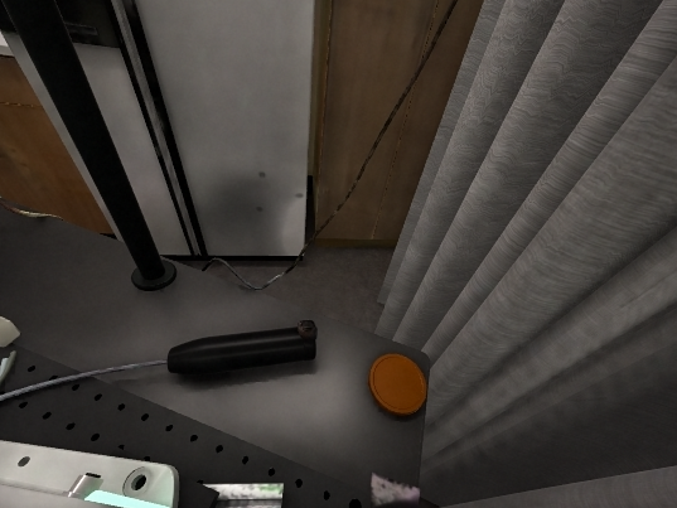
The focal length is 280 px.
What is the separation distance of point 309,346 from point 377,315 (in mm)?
1133

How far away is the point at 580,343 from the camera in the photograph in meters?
0.34

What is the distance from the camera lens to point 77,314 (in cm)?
34.1

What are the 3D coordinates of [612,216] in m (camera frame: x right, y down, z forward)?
(0.285, -0.039, 0.272)

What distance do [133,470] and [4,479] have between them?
2.97 inches

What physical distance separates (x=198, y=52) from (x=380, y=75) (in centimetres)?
62.1

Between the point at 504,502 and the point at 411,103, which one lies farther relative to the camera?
the point at 411,103

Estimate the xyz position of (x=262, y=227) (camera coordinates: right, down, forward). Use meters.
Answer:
(-0.356, -0.125, 1.355)

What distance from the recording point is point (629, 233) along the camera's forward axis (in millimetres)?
276

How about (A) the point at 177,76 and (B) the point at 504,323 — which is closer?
(B) the point at 504,323

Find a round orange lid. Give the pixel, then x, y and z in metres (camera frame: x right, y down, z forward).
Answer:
[392,377], at (0.065, 0.145, 0.317)

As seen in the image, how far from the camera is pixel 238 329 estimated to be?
1.151 ft

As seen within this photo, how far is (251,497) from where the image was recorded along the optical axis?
20.9 centimetres

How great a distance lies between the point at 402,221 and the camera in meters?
1.58

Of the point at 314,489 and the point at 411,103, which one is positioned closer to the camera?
the point at 314,489

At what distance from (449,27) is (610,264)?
1.06 meters

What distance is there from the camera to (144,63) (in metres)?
0.87

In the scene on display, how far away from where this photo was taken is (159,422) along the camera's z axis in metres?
0.26

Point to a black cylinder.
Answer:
[246,353]
